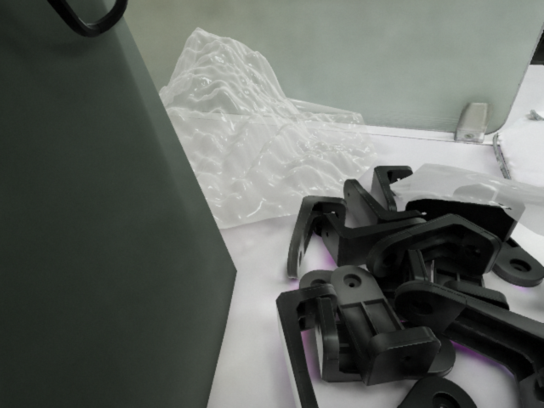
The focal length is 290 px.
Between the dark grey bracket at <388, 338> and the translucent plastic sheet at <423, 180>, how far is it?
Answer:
18.4 centimeters.
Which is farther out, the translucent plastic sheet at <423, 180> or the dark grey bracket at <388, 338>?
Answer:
The translucent plastic sheet.
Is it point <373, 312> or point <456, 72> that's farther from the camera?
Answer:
Point <456, 72>.
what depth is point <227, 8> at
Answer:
48.8 centimeters.
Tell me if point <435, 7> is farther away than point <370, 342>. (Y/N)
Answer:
Y.
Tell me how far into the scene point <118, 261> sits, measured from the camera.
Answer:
11.7 centimeters.
